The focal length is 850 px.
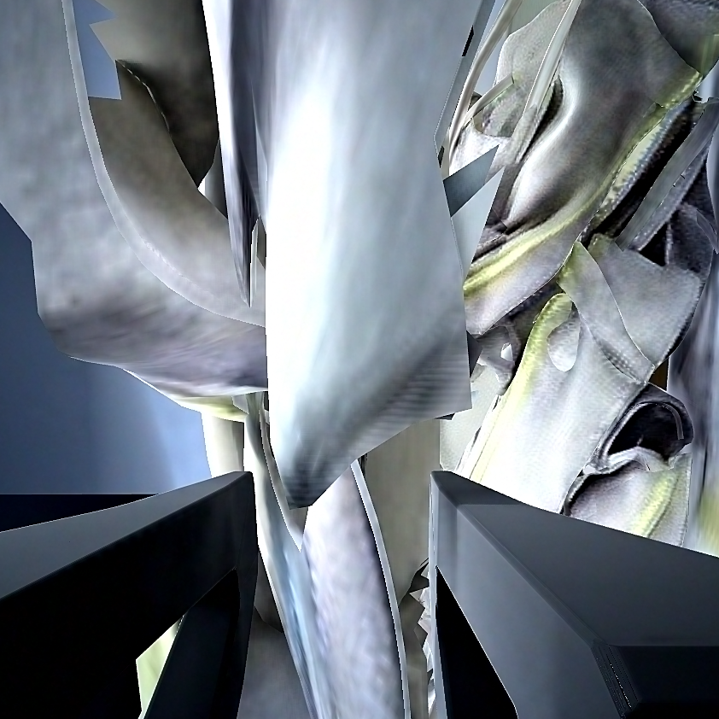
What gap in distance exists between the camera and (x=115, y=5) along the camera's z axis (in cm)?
12.2

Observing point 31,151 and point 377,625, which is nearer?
point 31,151

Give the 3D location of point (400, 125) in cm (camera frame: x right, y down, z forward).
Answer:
(0.4, -2.2, 8.0)

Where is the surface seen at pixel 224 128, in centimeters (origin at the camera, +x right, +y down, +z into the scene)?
(-1.7, -3.0, 11.1)

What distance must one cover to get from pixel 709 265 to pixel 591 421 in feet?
0.380

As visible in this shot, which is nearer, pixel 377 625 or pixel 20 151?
pixel 20 151

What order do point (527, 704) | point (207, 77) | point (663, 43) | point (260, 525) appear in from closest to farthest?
point (527, 704) < point (207, 77) < point (260, 525) < point (663, 43)

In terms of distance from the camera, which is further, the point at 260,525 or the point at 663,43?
the point at 663,43

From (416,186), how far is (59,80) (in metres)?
0.042

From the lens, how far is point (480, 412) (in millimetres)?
711

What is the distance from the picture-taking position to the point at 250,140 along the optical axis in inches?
4.07

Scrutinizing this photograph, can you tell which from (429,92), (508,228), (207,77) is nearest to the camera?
(429,92)

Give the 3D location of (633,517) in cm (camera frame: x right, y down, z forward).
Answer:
(17.4, 10.1, 53.8)

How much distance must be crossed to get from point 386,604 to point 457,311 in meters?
0.071

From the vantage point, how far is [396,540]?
21.0 cm

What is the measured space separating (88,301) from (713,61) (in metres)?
0.430

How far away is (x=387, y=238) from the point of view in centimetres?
7.9

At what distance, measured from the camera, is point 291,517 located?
0.491ft

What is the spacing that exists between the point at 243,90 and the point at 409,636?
5.63 inches

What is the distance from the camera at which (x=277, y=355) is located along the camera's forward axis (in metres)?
0.085

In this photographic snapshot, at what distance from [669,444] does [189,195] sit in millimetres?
440

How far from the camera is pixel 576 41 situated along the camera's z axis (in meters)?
0.503

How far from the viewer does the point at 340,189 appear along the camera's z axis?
8.1 cm
